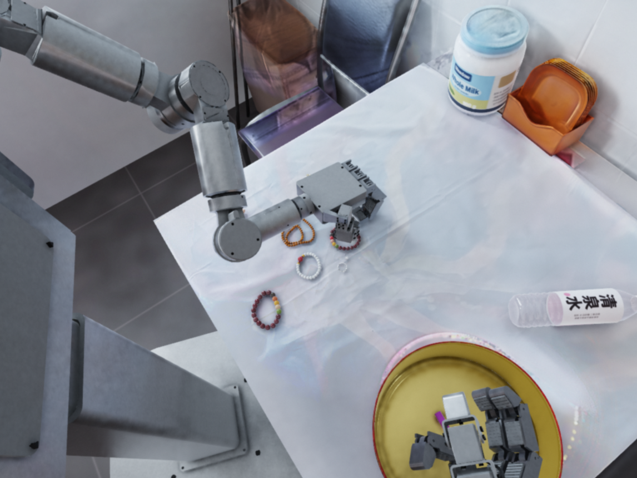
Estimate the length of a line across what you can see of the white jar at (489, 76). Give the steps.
Physical span ≈ 14.5 cm
Edges: (450, 70), (515, 80)
Apparent span = sqrt((515 - 450)^2 + (80 - 70)^2) = 66 px
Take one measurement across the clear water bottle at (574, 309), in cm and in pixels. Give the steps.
Physical span ≈ 6.0 cm
Edges: (573, 290), (575, 324)
Apparent span = sqrt((575 - 573)^2 + (324 - 290)^2) = 34 px
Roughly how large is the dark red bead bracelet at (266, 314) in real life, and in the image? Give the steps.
Physical span ≈ 8.0 cm
Edges: (266, 291), (266, 329)
Apparent span = 329 - 291 = 38 px
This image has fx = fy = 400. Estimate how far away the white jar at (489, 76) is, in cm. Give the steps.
Depth = focal length * physical span / apparent span = 400 * 14.5 / 66 = 87.9 cm
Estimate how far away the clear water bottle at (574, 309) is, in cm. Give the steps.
Depth = focal length * physical span / apparent span = 400 * 6.0 / 34 = 70.6 cm
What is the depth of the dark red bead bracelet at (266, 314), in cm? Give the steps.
Depth = focal length * physical span / apparent span = 400 * 8.0 / 38 = 84.2 cm
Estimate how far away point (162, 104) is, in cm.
65.7
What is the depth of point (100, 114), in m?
1.808
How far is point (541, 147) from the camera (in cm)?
91.8
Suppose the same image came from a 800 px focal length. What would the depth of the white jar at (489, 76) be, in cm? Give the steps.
Depth = focal length * physical span / apparent span = 800 * 14.5 / 66 = 175.8 cm
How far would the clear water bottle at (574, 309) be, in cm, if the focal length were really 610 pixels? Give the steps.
Depth = focal length * physical span / apparent span = 610 * 6.0 / 34 = 107.6 cm
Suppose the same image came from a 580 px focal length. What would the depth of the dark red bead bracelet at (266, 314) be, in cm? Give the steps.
Depth = focal length * physical span / apparent span = 580 * 8.0 / 38 = 122.1 cm
